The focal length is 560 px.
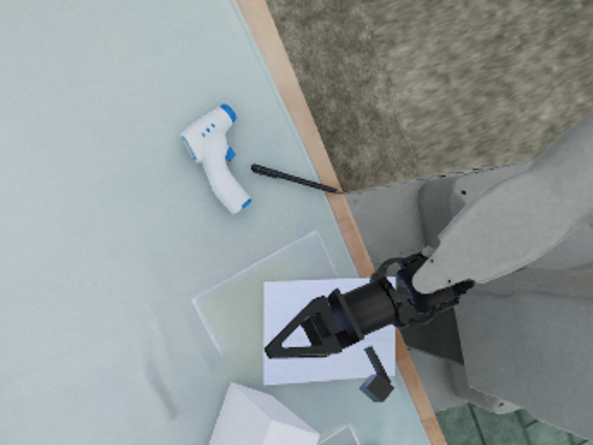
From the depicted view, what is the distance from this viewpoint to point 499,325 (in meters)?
0.857

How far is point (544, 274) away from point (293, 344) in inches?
15.44

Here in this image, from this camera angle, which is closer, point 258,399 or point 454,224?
point 454,224

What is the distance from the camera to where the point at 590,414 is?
74.8cm

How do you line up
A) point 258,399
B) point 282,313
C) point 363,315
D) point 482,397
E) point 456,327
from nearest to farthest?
point 363,315 → point 258,399 → point 282,313 → point 456,327 → point 482,397

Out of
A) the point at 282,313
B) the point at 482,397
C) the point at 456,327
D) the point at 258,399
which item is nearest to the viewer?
the point at 258,399

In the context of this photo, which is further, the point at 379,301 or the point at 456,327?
the point at 456,327

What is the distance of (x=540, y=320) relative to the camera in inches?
31.00

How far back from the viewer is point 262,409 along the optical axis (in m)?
0.687

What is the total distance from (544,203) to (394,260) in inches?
6.59

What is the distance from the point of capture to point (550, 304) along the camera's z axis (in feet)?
2.519

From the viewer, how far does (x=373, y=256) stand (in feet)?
4.012

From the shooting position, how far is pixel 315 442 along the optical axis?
26.46 inches

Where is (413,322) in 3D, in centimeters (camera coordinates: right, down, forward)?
(13.3, 12.0, 70.7)

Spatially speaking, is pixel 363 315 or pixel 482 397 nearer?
pixel 363 315

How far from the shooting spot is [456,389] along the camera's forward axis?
1.272 metres

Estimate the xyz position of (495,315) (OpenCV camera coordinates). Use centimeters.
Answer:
(27.1, 13.3, 85.9)

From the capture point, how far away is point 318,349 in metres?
0.654

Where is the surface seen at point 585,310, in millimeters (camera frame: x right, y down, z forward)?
(323, 103, 724)

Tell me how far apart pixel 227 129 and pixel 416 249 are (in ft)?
2.010

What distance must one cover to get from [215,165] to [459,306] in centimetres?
44.1

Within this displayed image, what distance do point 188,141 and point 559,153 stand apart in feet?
1.420

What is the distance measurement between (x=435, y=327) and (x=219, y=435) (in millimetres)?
440
